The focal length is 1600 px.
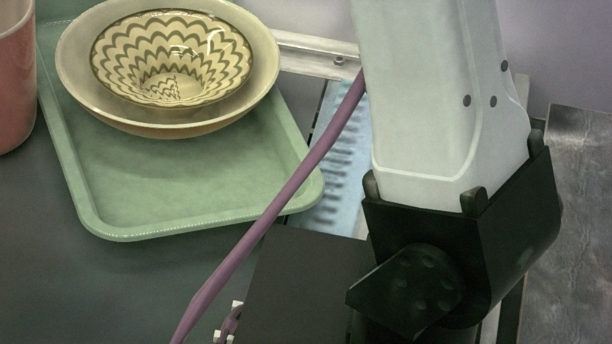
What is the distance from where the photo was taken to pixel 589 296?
904 millimetres

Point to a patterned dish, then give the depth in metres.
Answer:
[138,61], 0.989 metres

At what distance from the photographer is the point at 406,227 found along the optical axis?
72.2 cm

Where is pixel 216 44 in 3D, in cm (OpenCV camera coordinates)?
(-5.6, -7.9, 99.4)

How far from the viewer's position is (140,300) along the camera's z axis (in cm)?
87.4

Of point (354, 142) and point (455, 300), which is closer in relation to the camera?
point (455, 300)

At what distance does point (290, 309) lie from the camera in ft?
2.806

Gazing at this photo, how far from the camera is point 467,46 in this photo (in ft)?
2.222

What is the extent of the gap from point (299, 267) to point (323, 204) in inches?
2.99

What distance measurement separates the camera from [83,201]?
35.16 inches

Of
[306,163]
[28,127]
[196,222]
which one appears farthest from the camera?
[28,127]

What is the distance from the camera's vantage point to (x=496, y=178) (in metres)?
0.709

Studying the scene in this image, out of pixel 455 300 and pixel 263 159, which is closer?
pixel 455 300

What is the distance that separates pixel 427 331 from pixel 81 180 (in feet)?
0.797

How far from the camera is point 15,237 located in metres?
0.904

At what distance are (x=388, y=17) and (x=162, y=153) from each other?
12.29 inches

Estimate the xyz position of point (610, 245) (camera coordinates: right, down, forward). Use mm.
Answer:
(178, 43, 937)

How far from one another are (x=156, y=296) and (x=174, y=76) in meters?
0.178
